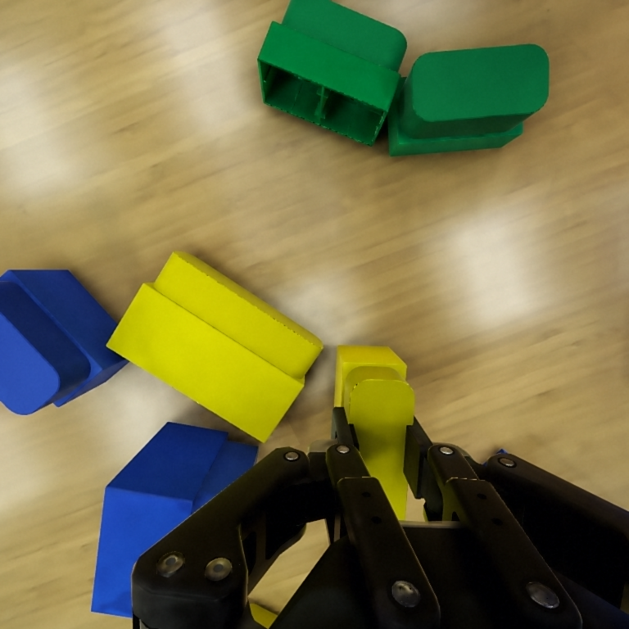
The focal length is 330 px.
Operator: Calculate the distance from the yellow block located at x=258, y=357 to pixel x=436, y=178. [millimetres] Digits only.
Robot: 139
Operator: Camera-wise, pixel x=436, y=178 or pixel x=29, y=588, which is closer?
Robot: pixel x=436, y=178
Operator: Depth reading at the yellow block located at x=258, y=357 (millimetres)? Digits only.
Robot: 167
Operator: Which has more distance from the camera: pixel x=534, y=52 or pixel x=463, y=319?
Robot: pixel x=463, y=319
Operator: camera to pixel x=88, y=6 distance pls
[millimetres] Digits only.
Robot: 174
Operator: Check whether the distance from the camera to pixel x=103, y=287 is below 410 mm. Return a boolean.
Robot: true
